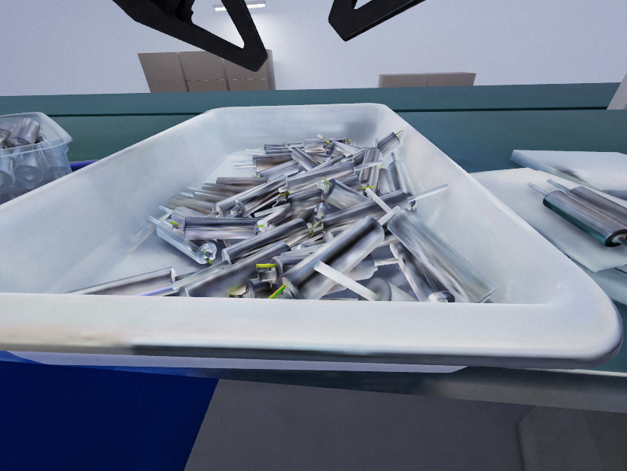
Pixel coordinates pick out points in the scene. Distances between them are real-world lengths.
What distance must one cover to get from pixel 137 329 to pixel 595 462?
745mm

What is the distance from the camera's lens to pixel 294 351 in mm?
65

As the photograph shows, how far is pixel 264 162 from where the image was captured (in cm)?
27.9

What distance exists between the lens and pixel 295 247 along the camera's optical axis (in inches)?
5.43

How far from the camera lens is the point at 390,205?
0.138 metres

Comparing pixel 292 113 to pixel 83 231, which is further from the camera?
pixel 292 113

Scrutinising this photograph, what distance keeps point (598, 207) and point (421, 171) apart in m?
0.124

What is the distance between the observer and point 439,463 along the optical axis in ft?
2.205

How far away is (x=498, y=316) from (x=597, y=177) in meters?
0.284

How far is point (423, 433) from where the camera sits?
71.9cm

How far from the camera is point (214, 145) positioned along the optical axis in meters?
0.311

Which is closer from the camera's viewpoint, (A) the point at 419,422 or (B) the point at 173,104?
(A) the point at 419,422

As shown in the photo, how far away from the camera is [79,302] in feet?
0.251

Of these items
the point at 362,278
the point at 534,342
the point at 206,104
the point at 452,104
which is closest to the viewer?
the point at 534,342

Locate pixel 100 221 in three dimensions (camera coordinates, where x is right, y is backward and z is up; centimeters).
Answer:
(-13.9, -16.2, 1.1)

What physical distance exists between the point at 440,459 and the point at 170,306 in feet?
2.900

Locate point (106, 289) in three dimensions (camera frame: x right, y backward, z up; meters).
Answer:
(-0.105, -0.130, -0.026)
